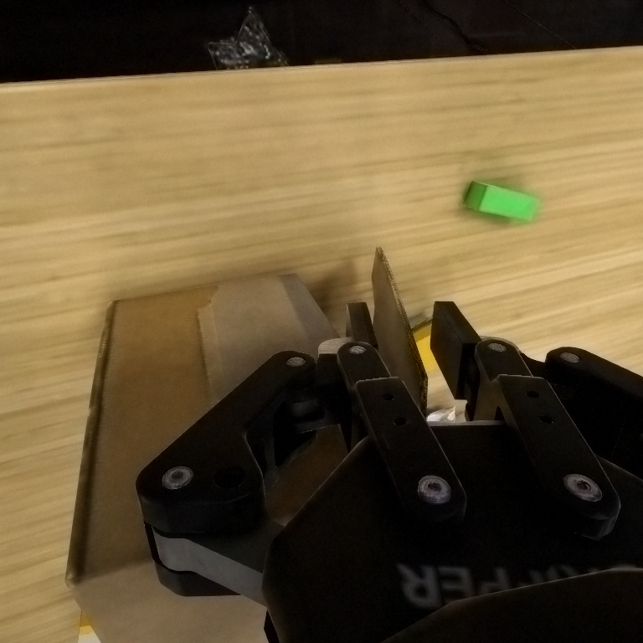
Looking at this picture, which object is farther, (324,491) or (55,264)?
(55,264)

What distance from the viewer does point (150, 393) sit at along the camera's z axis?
0.546 feet

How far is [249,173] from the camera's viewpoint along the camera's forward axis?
229 millimetres

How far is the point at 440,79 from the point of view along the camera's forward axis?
0.240 metres

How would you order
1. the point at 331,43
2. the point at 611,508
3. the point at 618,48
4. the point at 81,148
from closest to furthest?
the point at 611,508
the point at 81,148
the point at 618,48
the point at 331,43

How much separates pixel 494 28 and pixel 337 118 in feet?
4.150

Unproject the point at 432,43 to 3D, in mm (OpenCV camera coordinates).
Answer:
(297, -742, 1139)

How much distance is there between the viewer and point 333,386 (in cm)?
12.1

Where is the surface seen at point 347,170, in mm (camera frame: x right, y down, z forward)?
(15, -88, 247)

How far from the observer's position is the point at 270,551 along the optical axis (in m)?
0.072

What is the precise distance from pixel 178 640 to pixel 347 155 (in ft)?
0.758

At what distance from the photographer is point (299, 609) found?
0.062 meters

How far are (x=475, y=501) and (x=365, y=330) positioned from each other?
73 millimetres

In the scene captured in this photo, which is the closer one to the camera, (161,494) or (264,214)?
(161,494)

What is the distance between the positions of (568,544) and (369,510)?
33mm

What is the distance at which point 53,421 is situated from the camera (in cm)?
26.0

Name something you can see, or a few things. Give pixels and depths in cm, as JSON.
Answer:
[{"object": "small green block", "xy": [496, 200], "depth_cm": 27.3}]

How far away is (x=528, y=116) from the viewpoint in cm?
27.0
